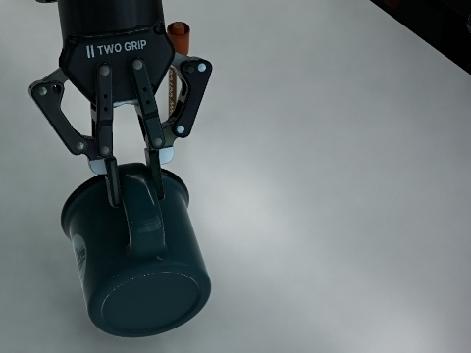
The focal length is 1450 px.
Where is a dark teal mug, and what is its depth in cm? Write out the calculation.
Position in the image: (121, 267)
Opposite edges: (77, 268), (195, 232)
Size in pixels = sqrt((195 - 77)**2 + (268 - 232)**2) = 123 px
Physical size ~ 9.3 cm
Depth = focal length * physical size / size in pixels = 1450 * 9.3 / 123 = 109.6 cm
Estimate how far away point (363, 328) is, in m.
1.165
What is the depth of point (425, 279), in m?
1.198
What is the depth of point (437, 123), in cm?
132.0
